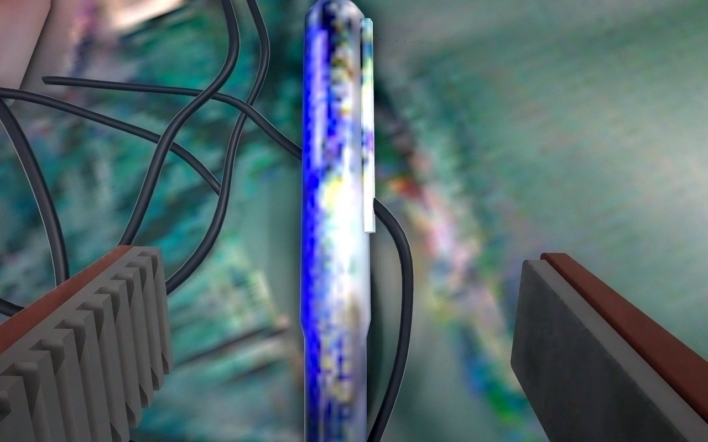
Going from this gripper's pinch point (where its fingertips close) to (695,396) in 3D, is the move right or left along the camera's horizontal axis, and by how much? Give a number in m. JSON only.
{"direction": "right", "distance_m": 0.030}

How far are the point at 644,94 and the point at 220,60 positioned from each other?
0.353 ft

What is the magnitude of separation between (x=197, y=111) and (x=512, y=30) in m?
0.083

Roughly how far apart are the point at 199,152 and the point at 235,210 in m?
0.017

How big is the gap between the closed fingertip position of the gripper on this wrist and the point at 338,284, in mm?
29

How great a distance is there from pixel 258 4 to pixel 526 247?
92 millimetres

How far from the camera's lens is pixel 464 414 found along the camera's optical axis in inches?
4.57

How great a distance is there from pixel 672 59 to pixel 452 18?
0.187 ft

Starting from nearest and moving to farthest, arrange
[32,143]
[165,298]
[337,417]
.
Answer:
[165,298], [337,417], [32,143]

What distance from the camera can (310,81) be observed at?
114 millimetres

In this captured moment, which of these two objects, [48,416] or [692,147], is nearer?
[48,416]

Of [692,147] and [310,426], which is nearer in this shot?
[310,426]

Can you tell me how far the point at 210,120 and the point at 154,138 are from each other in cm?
1.4

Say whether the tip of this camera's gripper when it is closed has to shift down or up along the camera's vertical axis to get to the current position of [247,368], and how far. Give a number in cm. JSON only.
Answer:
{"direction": "down", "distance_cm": 2.1}

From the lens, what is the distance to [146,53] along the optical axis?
5.05 inches

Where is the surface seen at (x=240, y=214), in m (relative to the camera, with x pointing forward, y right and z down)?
(0.122, -0.027, -0.002)

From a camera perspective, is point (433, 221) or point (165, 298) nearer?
point (165, 298)

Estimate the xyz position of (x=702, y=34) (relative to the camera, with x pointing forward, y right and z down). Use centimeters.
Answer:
(13.0, 9.0, -4.8)

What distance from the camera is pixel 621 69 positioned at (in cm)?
12.8

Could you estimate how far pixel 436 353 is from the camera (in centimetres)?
11.8

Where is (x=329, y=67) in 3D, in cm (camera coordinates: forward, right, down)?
(11.3, -0.5, -3.4)

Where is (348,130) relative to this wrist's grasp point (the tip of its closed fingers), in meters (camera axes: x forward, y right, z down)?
(0.034, 0.000, -0.033)

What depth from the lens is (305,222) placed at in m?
0.111

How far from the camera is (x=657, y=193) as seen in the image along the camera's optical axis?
0.124 meters

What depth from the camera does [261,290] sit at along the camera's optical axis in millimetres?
120

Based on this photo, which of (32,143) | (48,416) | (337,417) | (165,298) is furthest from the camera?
(32,143)

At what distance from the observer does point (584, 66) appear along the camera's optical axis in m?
0.129
